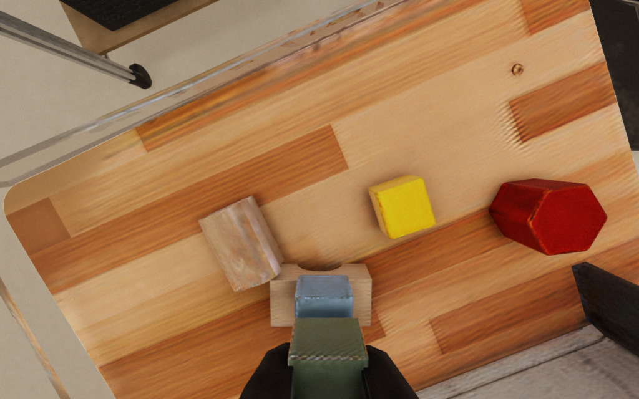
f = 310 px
As the crow flies, the yellow block seen at <408, 212> to the plain wooden block seen at <243, 256> is 9.8 cm.
The real-world width of the plain wooden block seen at <243, 256> is close to 3.7 cm.
The estimated width of the yellow block seen at <408, 212> is 3.4 cm.
